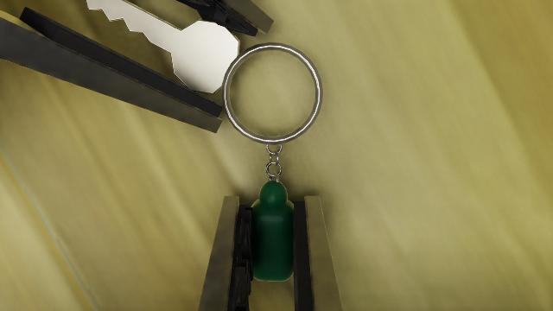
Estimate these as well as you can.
What is the distance between the point at (418, 236) and the green keychain charm at (273, 253), measured point to point? I need it in cm. A rough figure will do. 4 cm.
Report the depth value at the green keychain charm at (273, 253). I need it in cm. A rough figure will do. 14 cm.
How far is it from the point at (44, 242) over to the point at (320, 128)? I need it in cm. A rough figure will do. 9 cm.
Need depth of the point at (418, 236) from the camera. I need it in cm. A rough figure will do. 16 cm.
What's the depth to the point at (314, 41)? I need it in cm. A rough figure will do. 15 cm.
Distance of the point at (44, 242) from the lens? I need it in cm. A rough figure will do. 16 cm.
Camera-to-point at (320, 128) range? I need it in cm. A rough figure will do. 15 cm.
